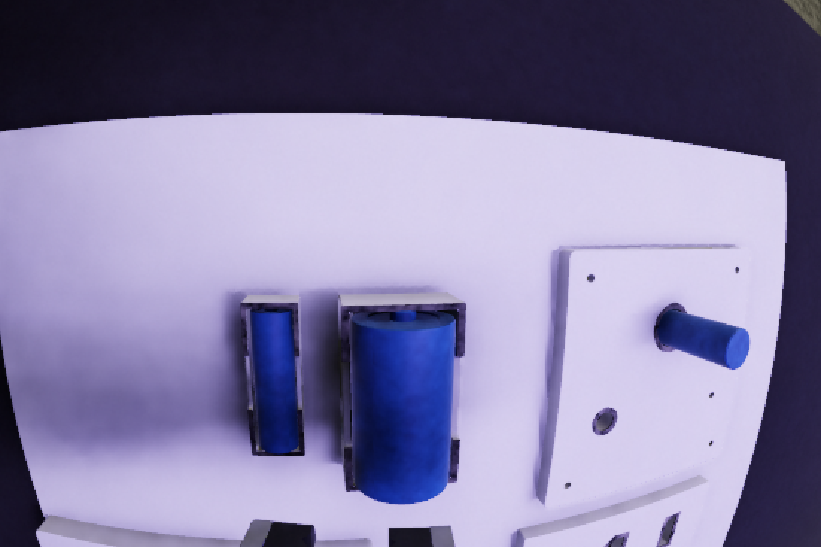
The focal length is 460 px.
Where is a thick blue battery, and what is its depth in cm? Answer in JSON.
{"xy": [410, 376], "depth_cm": 12.8}
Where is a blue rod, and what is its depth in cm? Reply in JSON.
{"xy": [687, 336], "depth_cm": 15.1}
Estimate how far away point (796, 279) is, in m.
0.20
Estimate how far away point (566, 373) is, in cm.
16.3
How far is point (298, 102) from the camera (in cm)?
15.9
